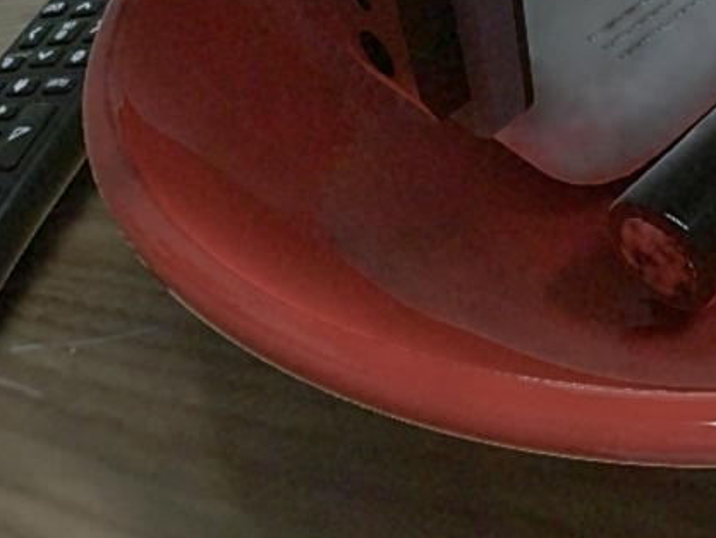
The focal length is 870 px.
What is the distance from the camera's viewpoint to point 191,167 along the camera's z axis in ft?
0.341

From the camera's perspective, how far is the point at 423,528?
11.2cm

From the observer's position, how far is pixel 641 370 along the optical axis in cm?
10.2

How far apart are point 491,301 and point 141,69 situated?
0.056 metres

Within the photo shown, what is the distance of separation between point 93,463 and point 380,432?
4.9 centimetres

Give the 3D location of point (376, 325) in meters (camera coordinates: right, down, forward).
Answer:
(0.002, 0.006, 0.098)

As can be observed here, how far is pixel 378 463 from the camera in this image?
12.1 cm

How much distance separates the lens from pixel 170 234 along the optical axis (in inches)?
3.04

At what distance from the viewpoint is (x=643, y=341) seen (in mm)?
108

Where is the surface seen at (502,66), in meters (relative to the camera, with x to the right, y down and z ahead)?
(0.016, -0.023, 0.096)

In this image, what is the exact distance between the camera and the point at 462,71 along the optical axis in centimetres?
9.9

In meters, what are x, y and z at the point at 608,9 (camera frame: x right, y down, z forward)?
(0.038, -0.040, 0.125)

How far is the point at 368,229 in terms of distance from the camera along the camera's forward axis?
12.5 centimetres

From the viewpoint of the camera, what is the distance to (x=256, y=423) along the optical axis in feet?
0.434
